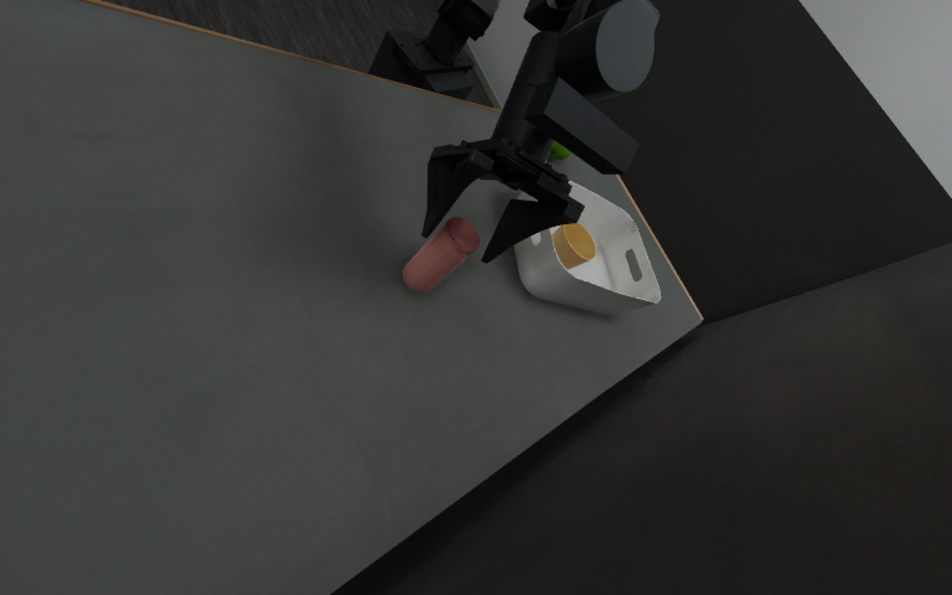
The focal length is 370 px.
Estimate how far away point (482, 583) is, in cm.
29.1
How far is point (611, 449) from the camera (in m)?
0.452
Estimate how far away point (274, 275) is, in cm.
37.0
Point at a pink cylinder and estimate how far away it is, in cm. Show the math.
Pixel: (450, 252)
Edge pixels: (427, 243), (453, 268)
Apparent size = sqrt((453 - 427)^2 + (268 - 243)^2) = 36 px
True size ≈ 4.1 cm
Depth = focal length * true size / apparent size = 370 * 4.1 / 36 = 42.1 cm
